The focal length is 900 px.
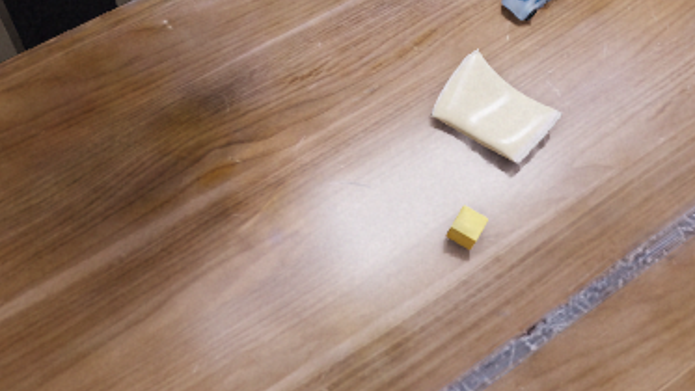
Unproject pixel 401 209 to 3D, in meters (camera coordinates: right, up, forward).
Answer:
(0.048, -0.012, 0.806)

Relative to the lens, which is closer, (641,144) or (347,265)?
(347,265)

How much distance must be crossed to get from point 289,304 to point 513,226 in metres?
0.213

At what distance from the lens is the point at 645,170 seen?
0.843 metres

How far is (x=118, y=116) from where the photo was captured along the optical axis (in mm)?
816

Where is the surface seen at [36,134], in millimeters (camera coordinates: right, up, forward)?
(-282, 55, 802)

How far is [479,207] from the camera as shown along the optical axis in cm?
81.4

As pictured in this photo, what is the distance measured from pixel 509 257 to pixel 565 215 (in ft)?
0.226

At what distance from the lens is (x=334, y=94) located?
844 mm

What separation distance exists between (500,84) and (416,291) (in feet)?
0.702

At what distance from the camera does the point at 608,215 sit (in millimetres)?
823

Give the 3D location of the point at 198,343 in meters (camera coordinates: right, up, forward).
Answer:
(-0.124, -0.123, 0.745)

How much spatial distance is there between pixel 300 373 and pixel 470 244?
184mm

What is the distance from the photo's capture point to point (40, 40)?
1204mm

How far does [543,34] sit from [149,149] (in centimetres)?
40.1

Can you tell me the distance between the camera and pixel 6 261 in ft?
2.481

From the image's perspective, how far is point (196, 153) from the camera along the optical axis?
0.809m

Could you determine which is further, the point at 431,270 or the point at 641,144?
the point at 641,144

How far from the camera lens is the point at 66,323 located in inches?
29.20

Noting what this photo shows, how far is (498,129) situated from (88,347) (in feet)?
1.334
